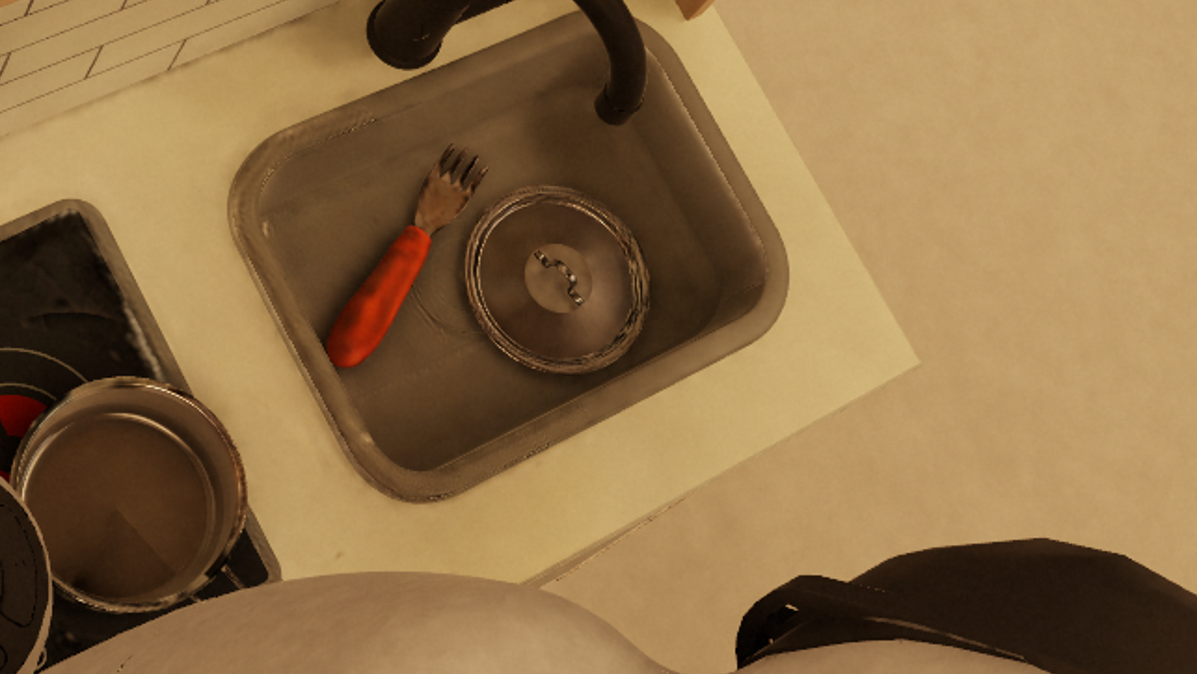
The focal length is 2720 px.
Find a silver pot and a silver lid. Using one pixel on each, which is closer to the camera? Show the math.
Silver pot: pixel (101, 464), depth ≈ 114.4 cm
Silver lid: pixel (522, 274), depth ≈ 132.4 cm
Compare the depths: 114.4 < 132.4
Answer: silver pot
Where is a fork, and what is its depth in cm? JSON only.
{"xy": [388, 296], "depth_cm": 128.2}
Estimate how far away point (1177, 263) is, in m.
2.234
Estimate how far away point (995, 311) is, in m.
2.151
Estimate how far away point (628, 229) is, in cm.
135.5
